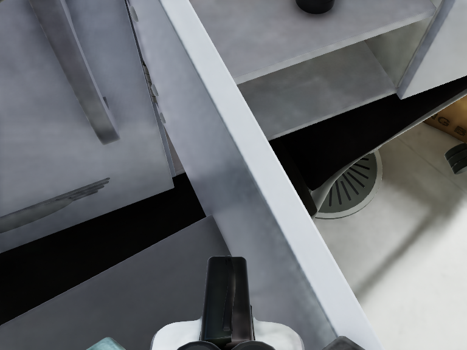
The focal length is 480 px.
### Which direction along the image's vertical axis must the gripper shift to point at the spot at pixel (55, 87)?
Up

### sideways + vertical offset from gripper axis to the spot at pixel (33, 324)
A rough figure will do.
Left: 10 centimetres, down: 9 centimetres

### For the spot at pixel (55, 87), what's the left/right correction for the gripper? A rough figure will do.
Left: 10 centimetres

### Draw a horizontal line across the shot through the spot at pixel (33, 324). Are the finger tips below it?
No

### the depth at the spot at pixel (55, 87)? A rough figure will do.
27 centimetres

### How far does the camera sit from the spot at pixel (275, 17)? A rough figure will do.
39 centimetres

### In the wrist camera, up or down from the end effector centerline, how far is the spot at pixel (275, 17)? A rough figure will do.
Up: 5 centimetres

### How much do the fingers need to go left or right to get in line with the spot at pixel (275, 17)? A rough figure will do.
Right: 4 centimetres

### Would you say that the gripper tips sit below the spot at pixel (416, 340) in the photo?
No

